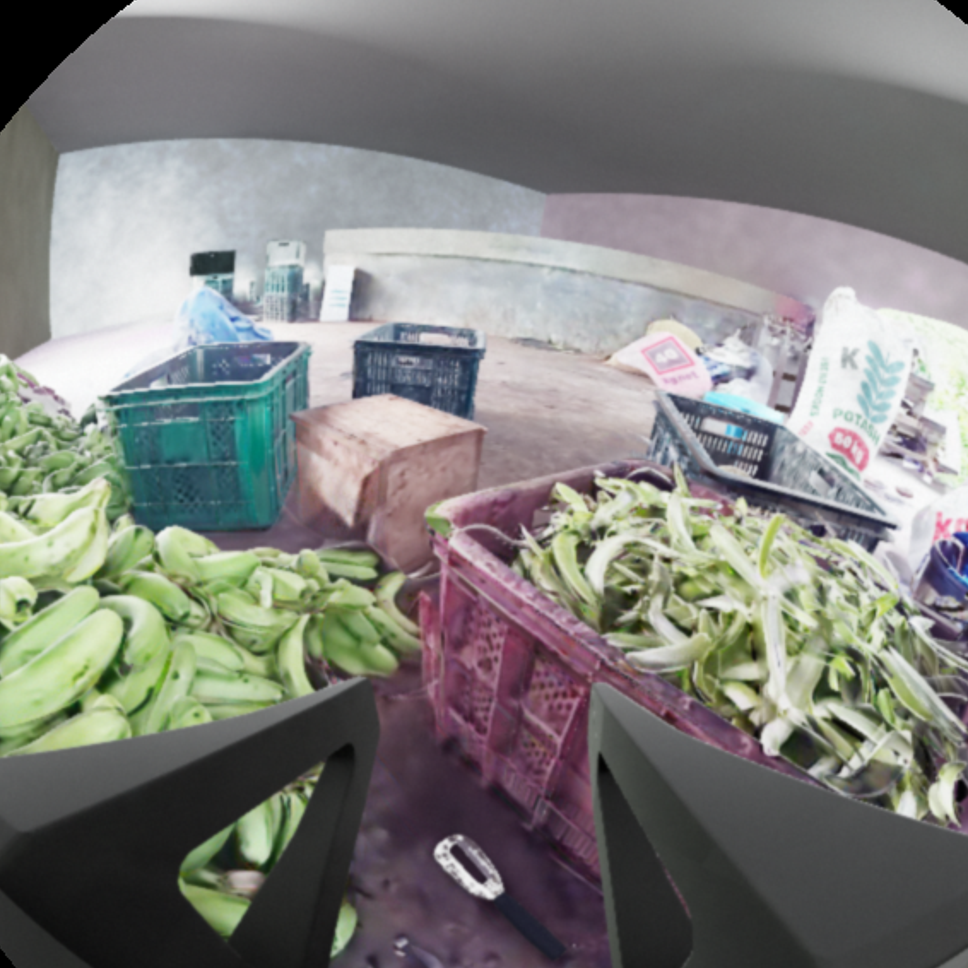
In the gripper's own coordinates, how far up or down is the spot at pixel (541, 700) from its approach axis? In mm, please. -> 163 mm down
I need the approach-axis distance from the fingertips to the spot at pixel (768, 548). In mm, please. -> 231 mm
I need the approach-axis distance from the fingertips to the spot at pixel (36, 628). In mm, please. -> 74 mm
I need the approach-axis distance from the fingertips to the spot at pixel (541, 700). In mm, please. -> 228 mm
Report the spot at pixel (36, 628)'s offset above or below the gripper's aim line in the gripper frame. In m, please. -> 0.047 m down
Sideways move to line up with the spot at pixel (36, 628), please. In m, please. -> 0.317 m to the left
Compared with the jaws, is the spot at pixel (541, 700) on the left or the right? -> right
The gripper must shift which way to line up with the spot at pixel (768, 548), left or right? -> right
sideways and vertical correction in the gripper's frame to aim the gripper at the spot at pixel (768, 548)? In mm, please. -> 188 mm to the right, 38 mm down
